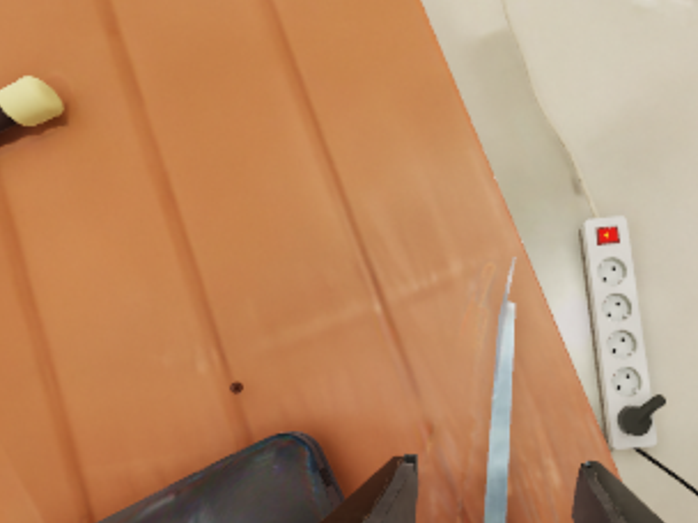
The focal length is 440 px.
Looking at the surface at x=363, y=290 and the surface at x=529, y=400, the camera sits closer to the surface at x=529, y=400.
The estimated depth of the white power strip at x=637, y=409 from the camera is 0.431 m.
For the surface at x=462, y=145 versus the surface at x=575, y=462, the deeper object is the surface at x=462, y=145.
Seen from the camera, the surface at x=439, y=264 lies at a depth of 0.156 m.
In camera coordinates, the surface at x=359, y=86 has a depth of 0.184 m.
